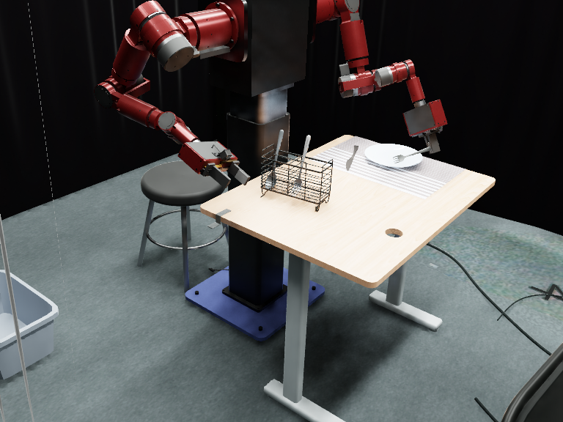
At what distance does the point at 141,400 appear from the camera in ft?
6.319

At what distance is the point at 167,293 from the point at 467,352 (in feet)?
3.896

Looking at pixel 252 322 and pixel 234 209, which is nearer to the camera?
pixel 234 209

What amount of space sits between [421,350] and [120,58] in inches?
56.61

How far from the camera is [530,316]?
2.374 metres

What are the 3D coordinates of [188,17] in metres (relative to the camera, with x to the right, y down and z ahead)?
(-0.259, -0.542, 1.664)

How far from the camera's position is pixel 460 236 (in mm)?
2918

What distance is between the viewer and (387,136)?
10.749ft

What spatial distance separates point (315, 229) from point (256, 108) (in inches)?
20.62

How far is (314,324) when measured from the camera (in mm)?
2292

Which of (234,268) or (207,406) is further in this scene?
(234,268)

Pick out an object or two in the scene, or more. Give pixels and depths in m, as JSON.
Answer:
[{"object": "stool", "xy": [170, 187], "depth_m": 2.324}]

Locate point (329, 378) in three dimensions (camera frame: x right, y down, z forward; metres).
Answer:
(0.164, 0.573, 2.039)

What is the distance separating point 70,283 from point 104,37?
1.281 meters

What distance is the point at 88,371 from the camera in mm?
2031

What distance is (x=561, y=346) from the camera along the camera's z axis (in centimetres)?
110.1

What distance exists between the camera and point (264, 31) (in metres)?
1.808

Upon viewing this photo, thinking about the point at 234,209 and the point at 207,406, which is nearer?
the point at 234,209
